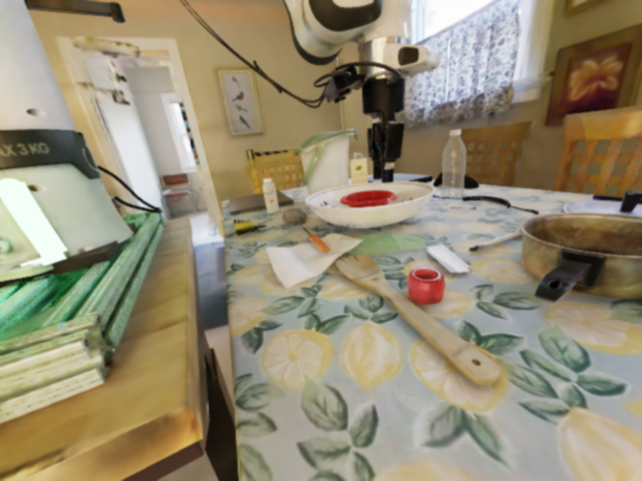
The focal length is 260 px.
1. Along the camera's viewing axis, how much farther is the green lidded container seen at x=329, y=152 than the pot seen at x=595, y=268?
56.2 cm behind.
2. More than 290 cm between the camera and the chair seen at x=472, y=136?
Nope.
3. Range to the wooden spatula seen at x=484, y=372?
Roughly 21.0 cm from the viewpoint.
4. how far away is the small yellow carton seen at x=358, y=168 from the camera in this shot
It's 96.8 cm away.
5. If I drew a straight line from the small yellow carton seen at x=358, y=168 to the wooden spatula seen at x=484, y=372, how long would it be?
My estimate is 84.8 cm.
